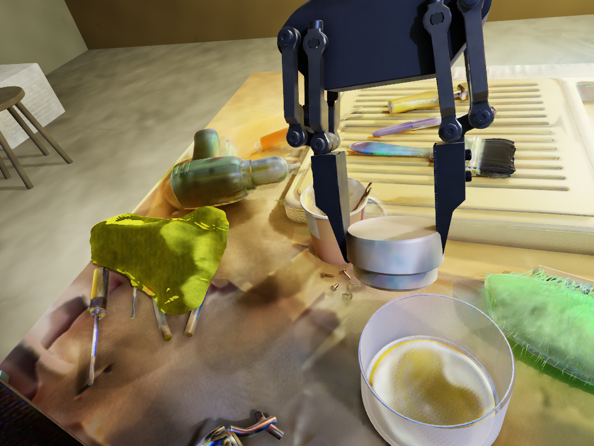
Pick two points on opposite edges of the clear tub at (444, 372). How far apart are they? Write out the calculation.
Physical size ≈ 12.7 cm
Opposite edges: (360, 369), (516, 369)
Size in the image = 516 - 360 = 156 px
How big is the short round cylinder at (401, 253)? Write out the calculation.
Physical size ≈ 4.7 cm
Opposite edges: (346, 256), (442, 251)
Size in the image = √((442 - 346)² + (256 - 251)²) = 96 px
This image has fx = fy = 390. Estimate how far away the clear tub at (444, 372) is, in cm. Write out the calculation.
Distance from the camera = focal length · physical size / size in the image = 390 · 12.7 / 156 = 31.8 cm
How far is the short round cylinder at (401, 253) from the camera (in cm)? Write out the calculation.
Distance from the camera = focal length · physical size / size in the image = 390 · 4.7 / 96 = 19.1 cm
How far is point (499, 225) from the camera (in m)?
0.433
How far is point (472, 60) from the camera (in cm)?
15.7
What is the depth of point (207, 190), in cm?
54.7
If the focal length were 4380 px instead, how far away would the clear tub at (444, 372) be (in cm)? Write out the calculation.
Distance from the camera = focal length · physical size / size in the image = 4380 · 12.7 / 156 = 356.6 cm
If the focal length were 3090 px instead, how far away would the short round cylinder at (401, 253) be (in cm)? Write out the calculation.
Distance from the camera = focal length · physical size / size in the image = 3090 · 4.7 / 96 = 151.3 cm
